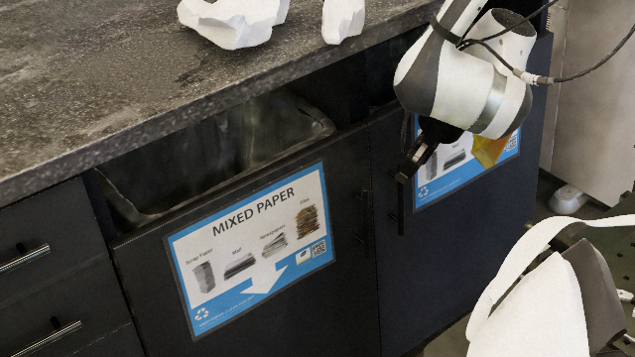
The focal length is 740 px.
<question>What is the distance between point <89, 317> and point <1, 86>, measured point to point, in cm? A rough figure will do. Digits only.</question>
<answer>35</answer>
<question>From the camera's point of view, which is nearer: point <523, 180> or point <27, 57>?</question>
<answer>point <27, 57></answer>
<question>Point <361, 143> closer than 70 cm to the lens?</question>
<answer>No.</answer>
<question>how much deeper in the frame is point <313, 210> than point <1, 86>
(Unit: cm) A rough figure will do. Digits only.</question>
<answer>17</answer>
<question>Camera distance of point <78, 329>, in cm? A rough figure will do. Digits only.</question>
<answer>105</answer>
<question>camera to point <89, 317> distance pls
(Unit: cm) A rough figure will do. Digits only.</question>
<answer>106</answer>
